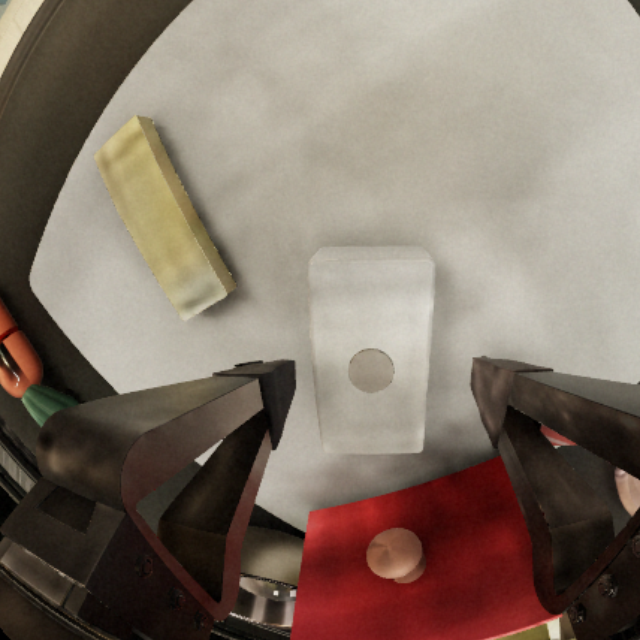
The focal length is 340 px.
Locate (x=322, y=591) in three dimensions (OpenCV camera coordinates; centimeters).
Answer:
(-0.5, 12.7, 12.6)

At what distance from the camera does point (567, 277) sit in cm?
10.9

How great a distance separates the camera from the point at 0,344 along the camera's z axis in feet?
0.493

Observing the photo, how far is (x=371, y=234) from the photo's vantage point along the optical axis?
115mm

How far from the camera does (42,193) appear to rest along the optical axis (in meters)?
0.136

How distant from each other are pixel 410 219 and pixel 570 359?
0.097 metres

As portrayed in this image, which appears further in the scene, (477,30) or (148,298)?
(148,298)

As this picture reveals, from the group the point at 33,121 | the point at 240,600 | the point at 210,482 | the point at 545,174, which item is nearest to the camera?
the point at 210,482

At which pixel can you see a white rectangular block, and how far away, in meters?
(391, 377), 0.108 meters

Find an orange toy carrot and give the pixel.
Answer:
(3, 335)

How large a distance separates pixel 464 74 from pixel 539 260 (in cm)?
7.5

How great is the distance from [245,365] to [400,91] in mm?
99

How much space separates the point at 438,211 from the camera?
10.8 cm

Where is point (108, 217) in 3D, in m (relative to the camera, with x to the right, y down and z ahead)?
(-0.095, -0.043, 0.127)

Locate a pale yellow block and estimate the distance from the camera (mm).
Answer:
[193,284], 121 mm

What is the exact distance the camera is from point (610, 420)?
0.037 m

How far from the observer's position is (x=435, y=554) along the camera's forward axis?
0.117 m

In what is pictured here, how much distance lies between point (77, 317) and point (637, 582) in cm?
22.1

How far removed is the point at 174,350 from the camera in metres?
0.148

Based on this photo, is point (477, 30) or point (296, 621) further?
point (296, 621)
